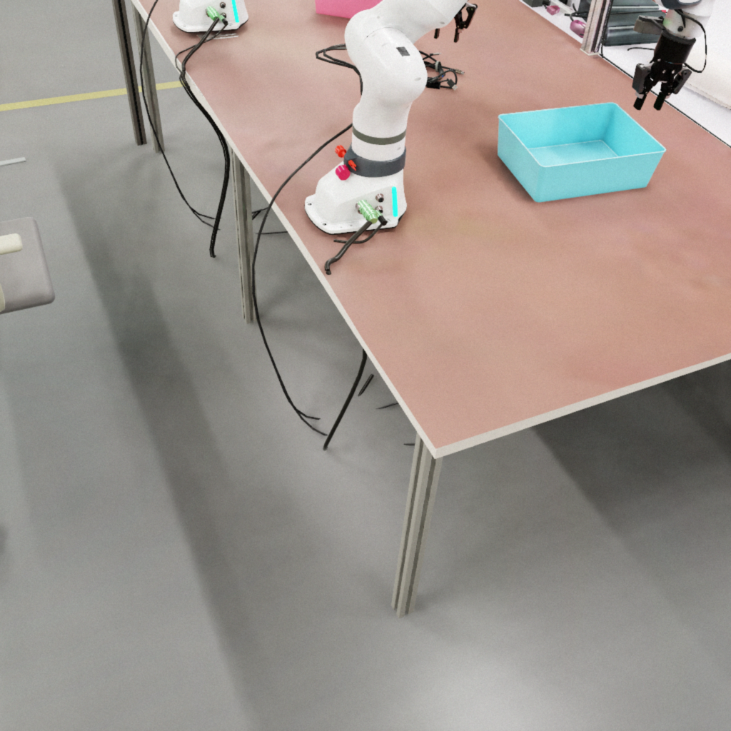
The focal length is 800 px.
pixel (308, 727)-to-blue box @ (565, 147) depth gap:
1.1 feet
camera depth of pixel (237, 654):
5.8 feet
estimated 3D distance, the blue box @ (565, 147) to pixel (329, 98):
2.1 feet
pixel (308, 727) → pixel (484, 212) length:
3.9 feet
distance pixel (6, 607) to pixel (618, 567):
4.8 feet
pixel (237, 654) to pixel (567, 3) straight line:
7.5 feet
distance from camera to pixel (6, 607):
6.0 feet
